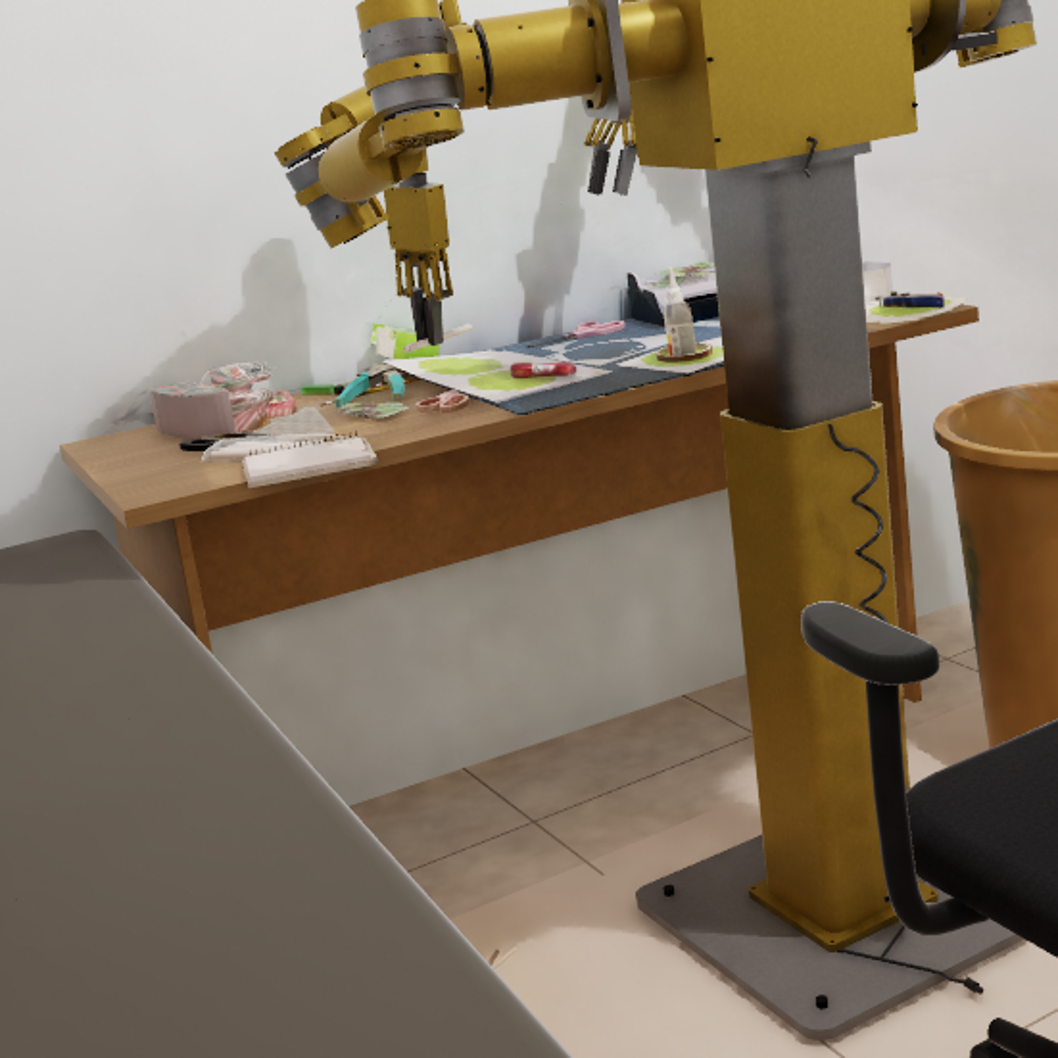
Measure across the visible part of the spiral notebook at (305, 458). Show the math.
Real span ≈ 16.7 cm
Edges: (244, 470), (370, 447)
Span in pixels = √((370 - 244)² + (470 - 447)²) = 128 px
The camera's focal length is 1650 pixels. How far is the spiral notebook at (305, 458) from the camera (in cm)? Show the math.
Depth = focal length · real span / span in pixels = 1650 · 16.7 / 128 = 215.3 cm
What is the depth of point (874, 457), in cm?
211.1
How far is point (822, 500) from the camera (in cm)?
207.8
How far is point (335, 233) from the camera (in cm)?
212.8
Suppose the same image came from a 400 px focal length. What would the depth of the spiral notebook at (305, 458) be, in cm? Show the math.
Depth = focal length · real span / span in pixels = 400 · 16.7 / 128 = 52.2 cm
